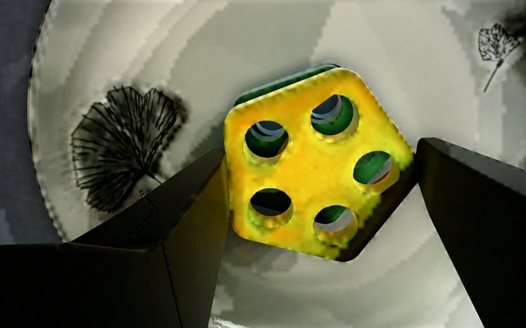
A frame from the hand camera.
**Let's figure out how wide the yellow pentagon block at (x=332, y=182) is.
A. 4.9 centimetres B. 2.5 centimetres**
A

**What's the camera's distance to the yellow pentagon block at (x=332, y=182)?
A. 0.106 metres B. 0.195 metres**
A

